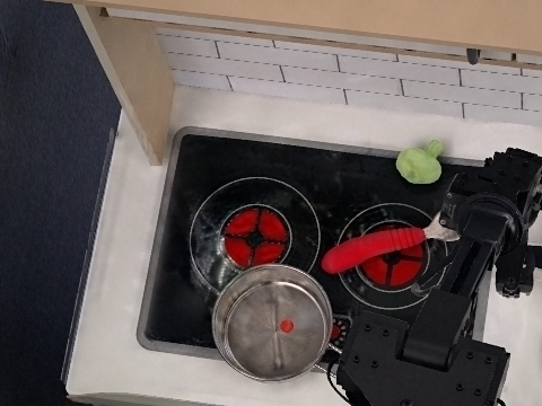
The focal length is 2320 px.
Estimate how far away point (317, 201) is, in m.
1.92
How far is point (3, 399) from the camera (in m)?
2.18
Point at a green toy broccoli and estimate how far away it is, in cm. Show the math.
Pixel: (425, 167)
Edges: (396, 161), (437, 161)
Size in the image = 437 - 396 = 41 px
Actual size ≈ 3.4 cm
Depth = focal length · actual size / size in the image = 2320 · 3.4 / 41 = 192.4 cm
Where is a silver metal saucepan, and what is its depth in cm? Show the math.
Pixel: (259, 331)
Edges: (213, 338), (331, 309)
Size in the image = √((331 - 213)² + (338 - 309)²) = 122 px
Actual size ≈ 9.8 cm
Depth = focal length · actual size / size in the image = 2320 · 9.8 / 122 = 186.4 cm
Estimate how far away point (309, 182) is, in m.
1.93
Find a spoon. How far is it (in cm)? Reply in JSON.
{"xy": [333, 257], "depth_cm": 189.0}
